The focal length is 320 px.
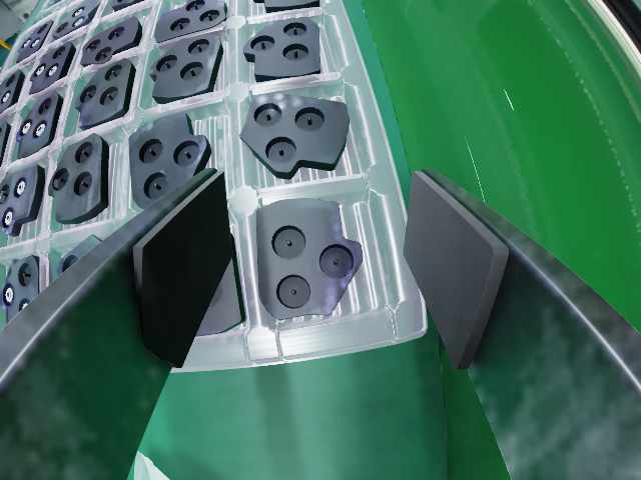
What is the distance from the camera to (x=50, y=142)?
0.140 meters

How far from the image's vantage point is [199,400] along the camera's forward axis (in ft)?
0.393

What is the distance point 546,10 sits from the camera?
184 mm

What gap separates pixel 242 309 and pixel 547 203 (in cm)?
16.1

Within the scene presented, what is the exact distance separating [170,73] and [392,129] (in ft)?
0.397

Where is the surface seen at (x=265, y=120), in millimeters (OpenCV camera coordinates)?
(-25, -56, 141)

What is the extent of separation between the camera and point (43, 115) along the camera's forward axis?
142mm

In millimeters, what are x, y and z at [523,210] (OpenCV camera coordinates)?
(104, -15, 141)

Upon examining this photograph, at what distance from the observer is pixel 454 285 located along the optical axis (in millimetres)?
61

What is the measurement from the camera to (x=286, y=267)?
122mm

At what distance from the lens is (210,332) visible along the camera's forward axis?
116 mm

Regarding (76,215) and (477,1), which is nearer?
(76,215)

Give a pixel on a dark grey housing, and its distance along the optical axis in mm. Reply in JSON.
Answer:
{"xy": [293, 230], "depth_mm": 129}

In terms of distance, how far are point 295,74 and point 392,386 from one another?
0.149m

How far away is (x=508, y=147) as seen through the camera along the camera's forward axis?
5.87 inches

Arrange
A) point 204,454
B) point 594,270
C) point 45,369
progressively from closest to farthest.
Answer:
point 45,369, point 204,454, point 594,270

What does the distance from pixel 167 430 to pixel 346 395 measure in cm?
8.3

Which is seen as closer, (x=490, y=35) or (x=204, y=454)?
(x=204, y=454)
